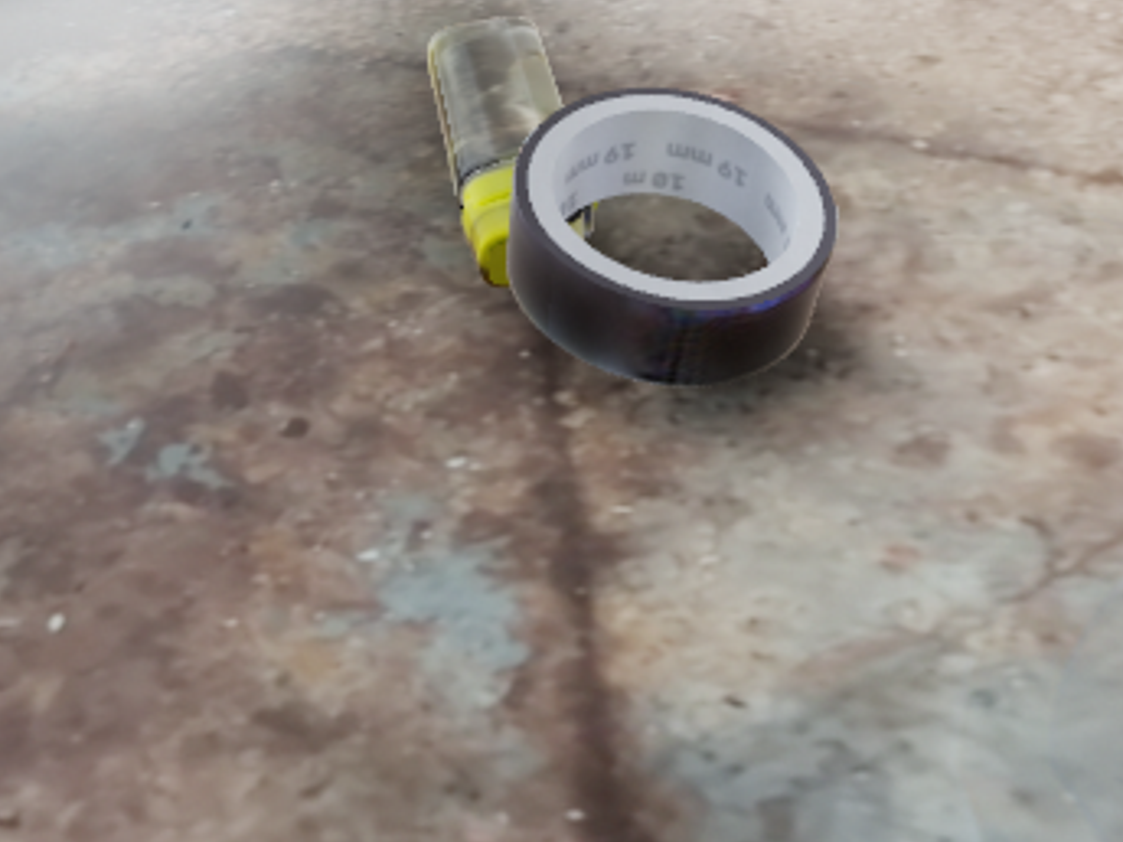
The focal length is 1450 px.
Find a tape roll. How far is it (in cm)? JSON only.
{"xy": [794, 239], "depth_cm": 23.7}
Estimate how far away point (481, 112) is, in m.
0.286
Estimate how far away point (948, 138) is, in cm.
29.1
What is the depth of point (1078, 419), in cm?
23.3
